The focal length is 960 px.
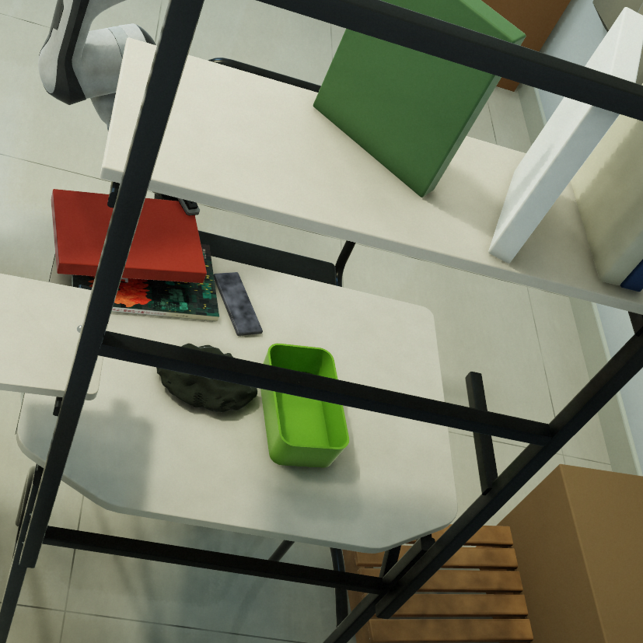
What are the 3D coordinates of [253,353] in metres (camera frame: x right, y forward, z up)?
(-0.100, 1.395, -0.047)

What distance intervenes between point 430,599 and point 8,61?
1879mm

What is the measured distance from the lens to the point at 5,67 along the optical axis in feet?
8.852

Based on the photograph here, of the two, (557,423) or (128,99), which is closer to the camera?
(128,99)

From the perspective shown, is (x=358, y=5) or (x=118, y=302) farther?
(x=118, y=302)

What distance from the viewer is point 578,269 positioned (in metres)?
0.932

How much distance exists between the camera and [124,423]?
1241 mm

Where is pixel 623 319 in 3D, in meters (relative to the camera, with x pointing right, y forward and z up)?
(0.833, 2.667, 0.004)

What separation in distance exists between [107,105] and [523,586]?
1.306 m

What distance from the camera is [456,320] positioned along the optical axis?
269.5cm

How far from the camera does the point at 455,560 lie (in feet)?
6.676

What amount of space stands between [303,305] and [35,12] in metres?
1.873

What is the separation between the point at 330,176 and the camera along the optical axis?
2.912 ft

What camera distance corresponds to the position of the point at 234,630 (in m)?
1.883

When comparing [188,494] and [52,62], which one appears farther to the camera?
[52,62]

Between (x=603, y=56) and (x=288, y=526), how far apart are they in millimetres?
693

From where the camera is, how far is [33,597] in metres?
1.781
